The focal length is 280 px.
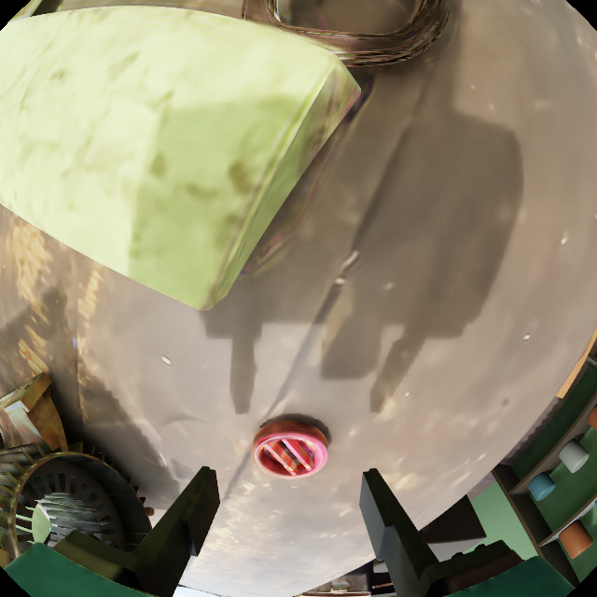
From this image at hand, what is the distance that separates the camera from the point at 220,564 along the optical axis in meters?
0.25

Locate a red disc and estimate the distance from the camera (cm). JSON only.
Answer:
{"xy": [302, 447], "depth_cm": 15.7}

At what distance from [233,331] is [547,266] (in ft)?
0.61

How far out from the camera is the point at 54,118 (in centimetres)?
6.0

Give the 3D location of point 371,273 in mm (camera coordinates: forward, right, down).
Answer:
(124, 34, -11)

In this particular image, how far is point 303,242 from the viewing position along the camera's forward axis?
12.0 centimetres

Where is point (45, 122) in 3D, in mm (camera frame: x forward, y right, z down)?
(60, -101, -70)

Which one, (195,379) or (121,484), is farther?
(121,484)

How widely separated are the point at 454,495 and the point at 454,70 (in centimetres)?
33.3

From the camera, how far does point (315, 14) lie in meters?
0.08

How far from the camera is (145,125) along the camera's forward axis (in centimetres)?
6.6

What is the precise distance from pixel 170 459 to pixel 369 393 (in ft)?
0.51

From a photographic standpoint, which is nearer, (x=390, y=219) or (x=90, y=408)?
(x=390, y=219)

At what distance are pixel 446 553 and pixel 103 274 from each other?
1.86 metres

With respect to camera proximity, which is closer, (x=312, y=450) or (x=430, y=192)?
(x=430, y=192)

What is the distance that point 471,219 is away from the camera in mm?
113

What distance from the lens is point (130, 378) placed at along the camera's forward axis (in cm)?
14.5

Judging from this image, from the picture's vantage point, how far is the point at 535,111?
0.09 metres
